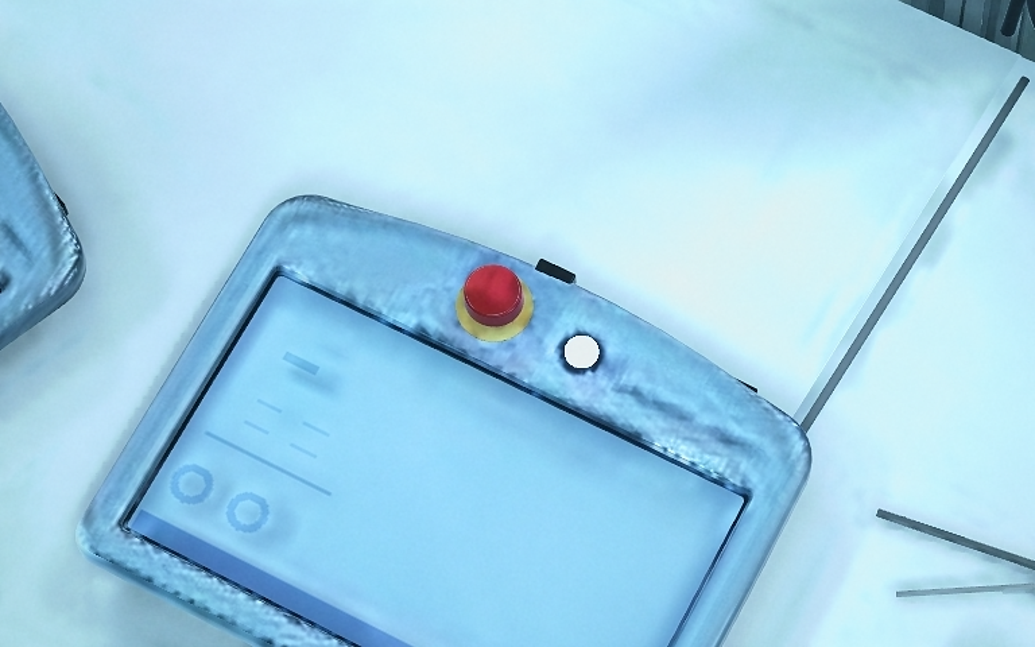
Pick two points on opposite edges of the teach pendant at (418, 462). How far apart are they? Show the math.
Actual size ≈ 30.7 cm
Edges: (187, 343), (732, 625)
Size in the image = √((732 - 187)² + (625 - 343)²) = 614 px
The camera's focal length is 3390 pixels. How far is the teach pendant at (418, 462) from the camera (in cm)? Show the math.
Distance = focal length · actual size / size in the image = 3390 · 30.7 / 614 = 169.5 cm
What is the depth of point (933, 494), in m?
1.691
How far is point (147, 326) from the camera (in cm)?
174.9
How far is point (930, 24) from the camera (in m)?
1.804
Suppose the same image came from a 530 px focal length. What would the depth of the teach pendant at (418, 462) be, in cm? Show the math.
Distance = focal length · actual size / size in the image = 530 · 30.7 / 614 = 26.5 cm
